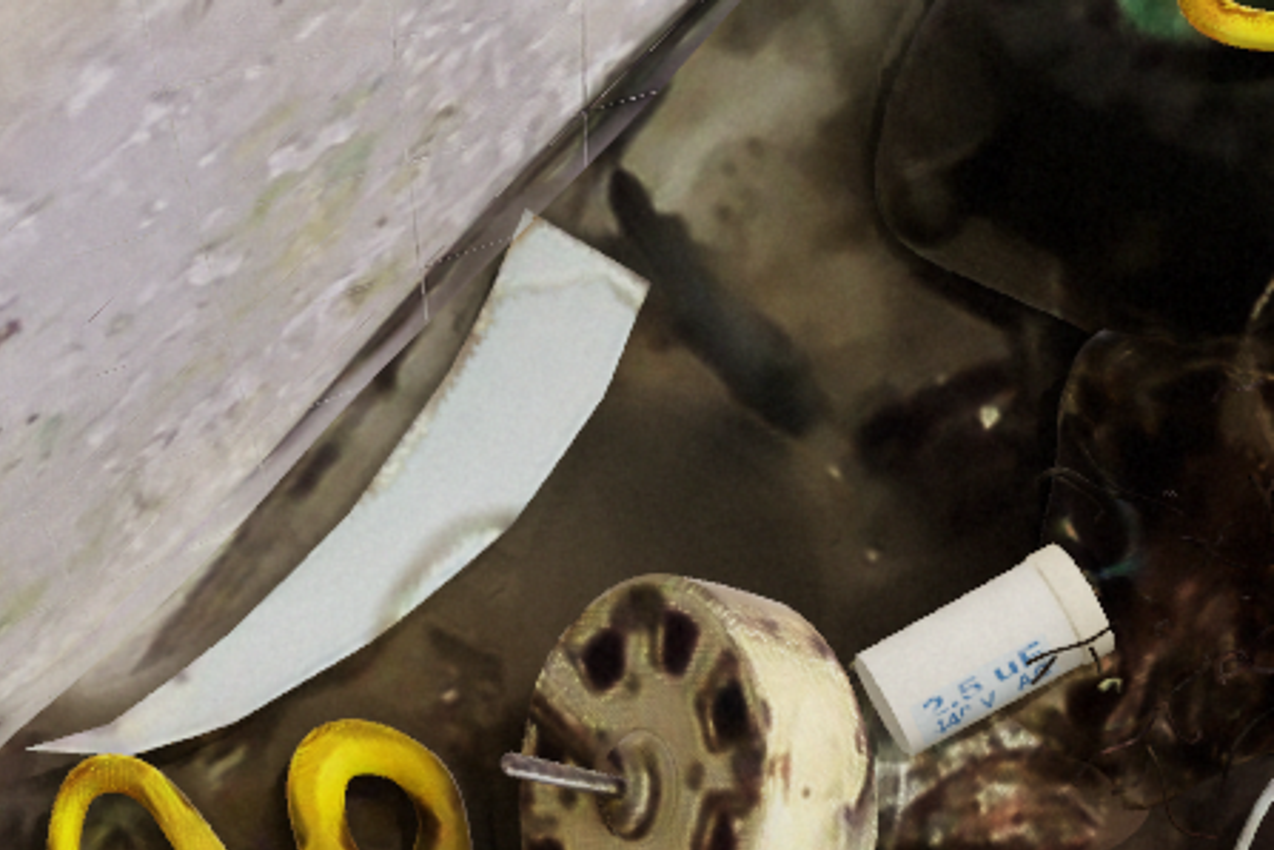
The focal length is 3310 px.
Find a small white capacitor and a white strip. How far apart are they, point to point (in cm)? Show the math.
Small white capacitor: at (950, 646), depth ≈ 77.6 cm
White strip: at (514, 369), depth ≈ 82.8 cm
Difference in the image plane ≈ 12.0 cm
Depth difference = 82.8 - 77.6 = 5.2 cm
Total distance = √(difference in the image plane² + depth difference²) = √(12.0² + 5.2²) = 13.1 cm
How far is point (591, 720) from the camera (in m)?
0.760
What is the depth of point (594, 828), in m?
0.752
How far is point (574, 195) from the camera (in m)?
0.843
